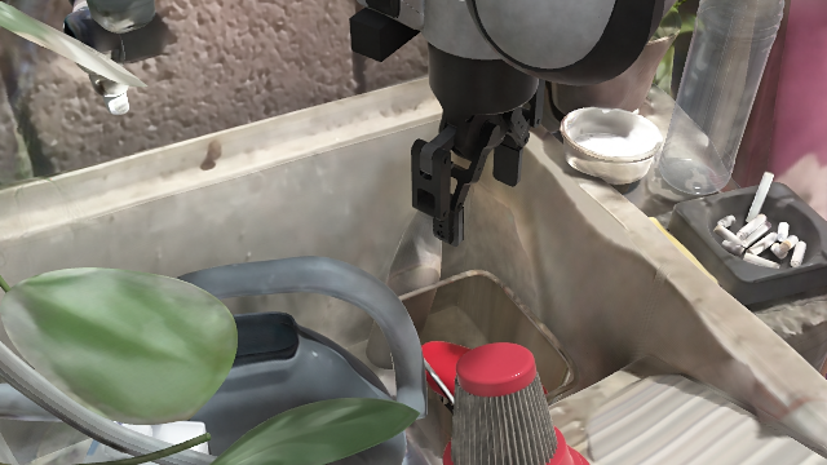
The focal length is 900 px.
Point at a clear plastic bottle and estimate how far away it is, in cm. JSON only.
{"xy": [711, 94], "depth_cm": 66.6}
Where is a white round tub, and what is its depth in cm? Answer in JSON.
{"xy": [626, 141], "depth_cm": 75.3}
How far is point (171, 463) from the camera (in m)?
0.566
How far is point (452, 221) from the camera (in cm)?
65.5
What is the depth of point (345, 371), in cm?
68.9
